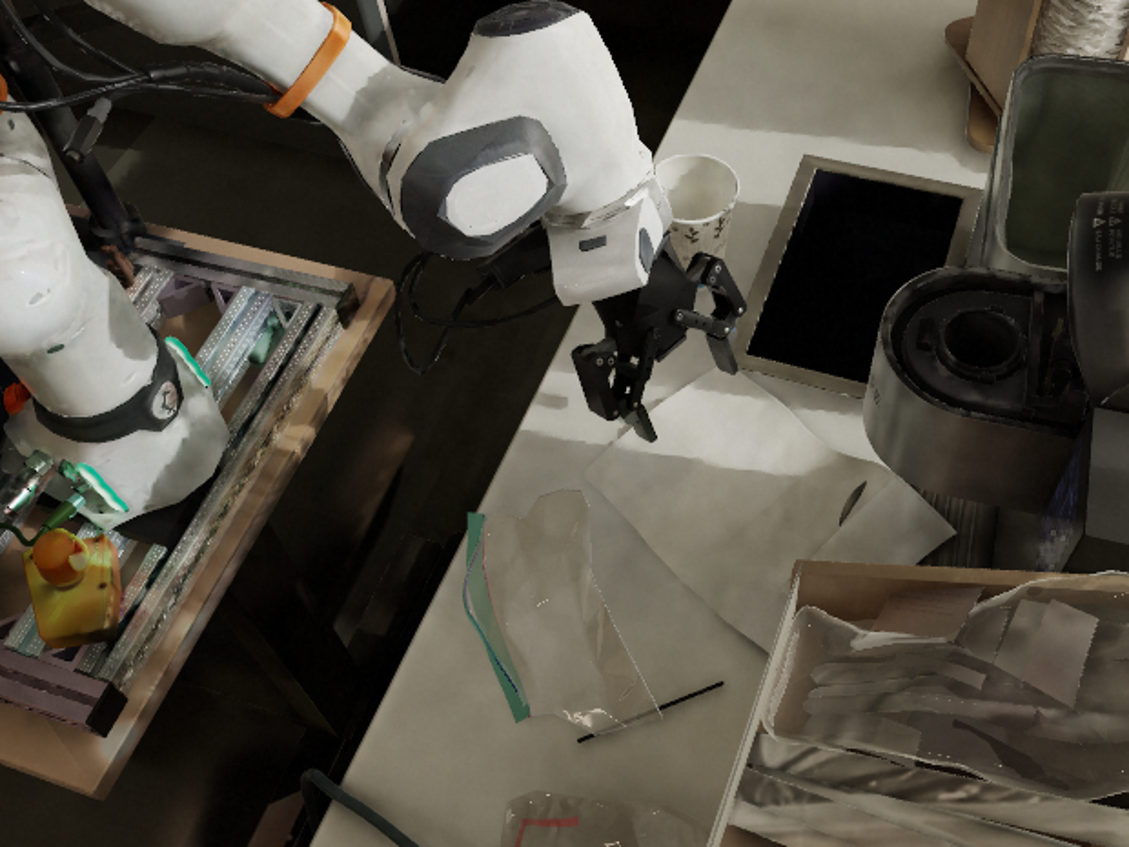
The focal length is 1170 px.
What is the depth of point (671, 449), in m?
1.024
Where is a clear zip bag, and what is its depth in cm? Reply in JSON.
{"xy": [563, 671], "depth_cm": 88.7}
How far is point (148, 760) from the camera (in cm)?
180.2
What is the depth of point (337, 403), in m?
2.174
